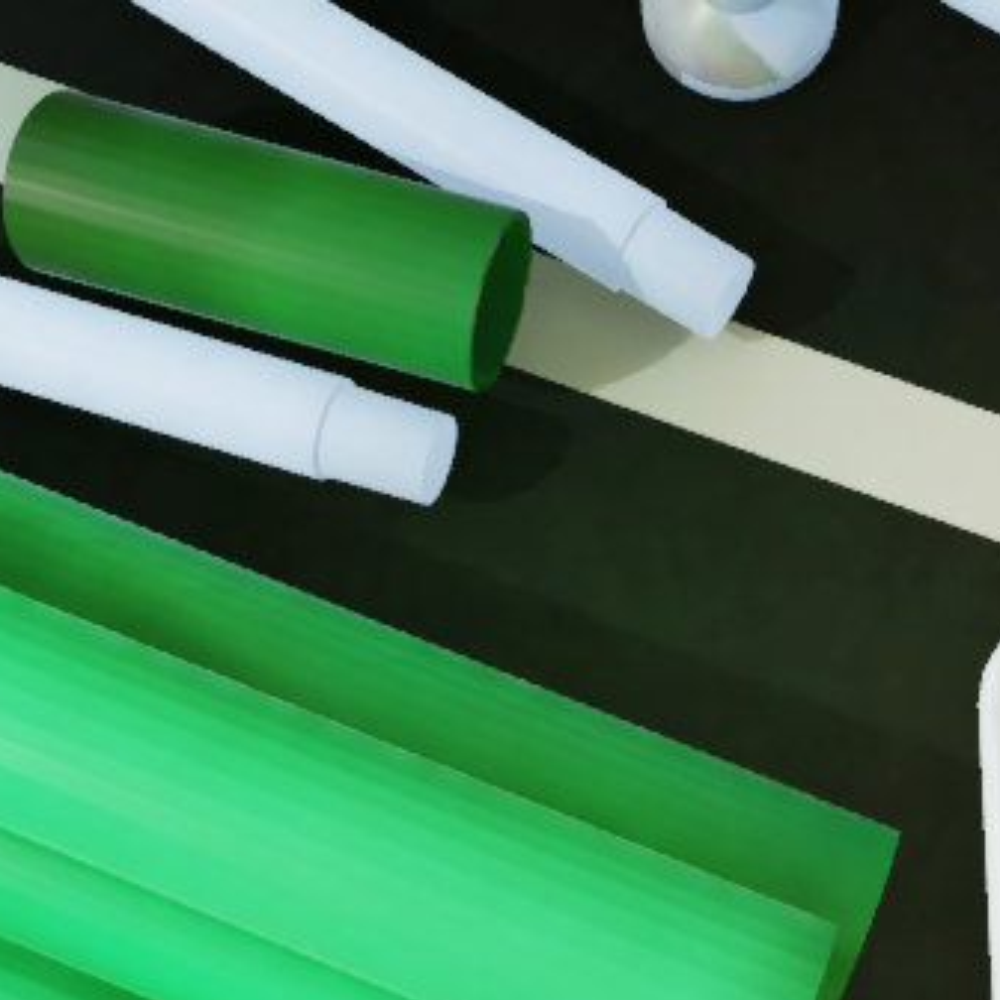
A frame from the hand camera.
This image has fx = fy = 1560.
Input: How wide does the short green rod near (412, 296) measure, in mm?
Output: Roughly 29 mm
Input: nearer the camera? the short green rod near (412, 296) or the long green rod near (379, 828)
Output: The long green rod
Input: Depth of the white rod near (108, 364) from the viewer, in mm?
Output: Roughly 253 mm
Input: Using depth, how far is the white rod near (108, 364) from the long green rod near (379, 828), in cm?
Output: Roughly 10.1 cm
